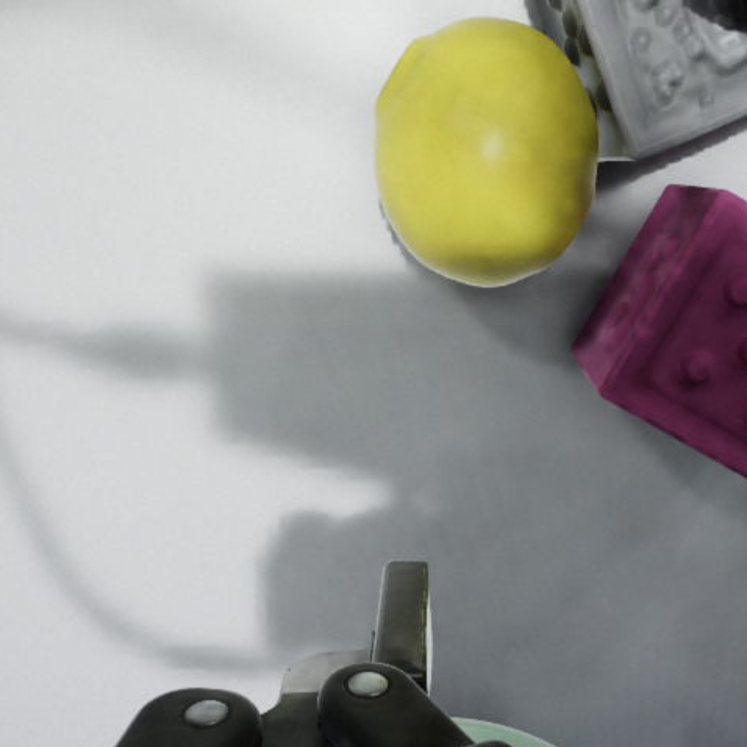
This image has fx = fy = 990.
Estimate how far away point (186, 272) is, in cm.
27.4
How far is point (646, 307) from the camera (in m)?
0.240
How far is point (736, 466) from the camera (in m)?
0.240
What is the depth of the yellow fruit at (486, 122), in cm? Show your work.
Physical size ≈ 5.9 cm
Opposite edges: (486, 15), (486, 287)
Size in the image = 287 - 15 = 272 px
Depth = focal length * physical size / size in the image = 990 * 5.9 / 272 = 21.5 cm
